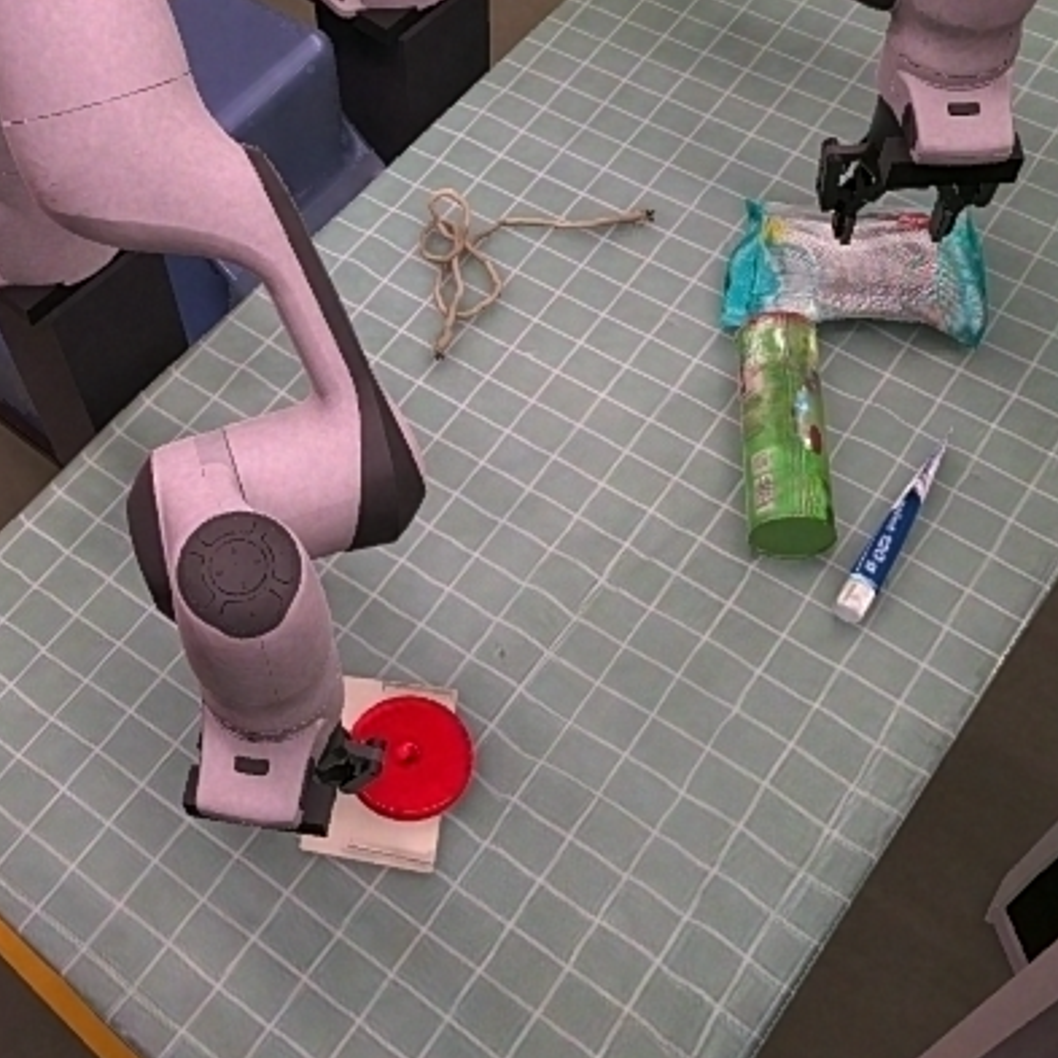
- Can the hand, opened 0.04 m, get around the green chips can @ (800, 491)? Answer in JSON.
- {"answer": false}
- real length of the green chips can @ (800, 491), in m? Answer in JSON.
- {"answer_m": 0.21}
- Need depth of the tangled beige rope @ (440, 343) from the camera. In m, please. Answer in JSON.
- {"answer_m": 1.31}
